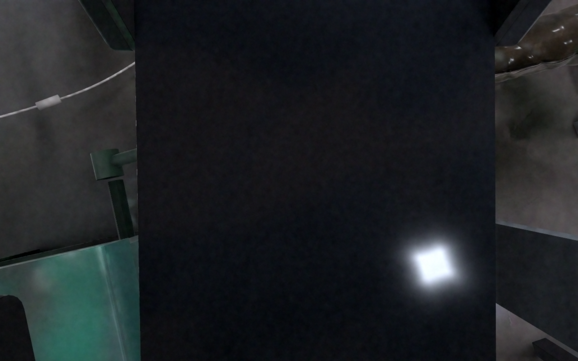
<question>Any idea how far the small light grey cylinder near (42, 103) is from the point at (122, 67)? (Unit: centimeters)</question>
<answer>22</answer>
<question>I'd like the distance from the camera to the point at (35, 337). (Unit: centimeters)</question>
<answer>27</answer>
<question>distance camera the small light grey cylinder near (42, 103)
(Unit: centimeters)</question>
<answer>93</answer>
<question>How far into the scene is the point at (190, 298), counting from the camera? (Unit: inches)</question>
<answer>3</answer>
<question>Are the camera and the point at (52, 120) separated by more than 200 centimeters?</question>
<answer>no</answer>
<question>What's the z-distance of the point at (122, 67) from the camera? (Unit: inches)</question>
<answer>40</answer>
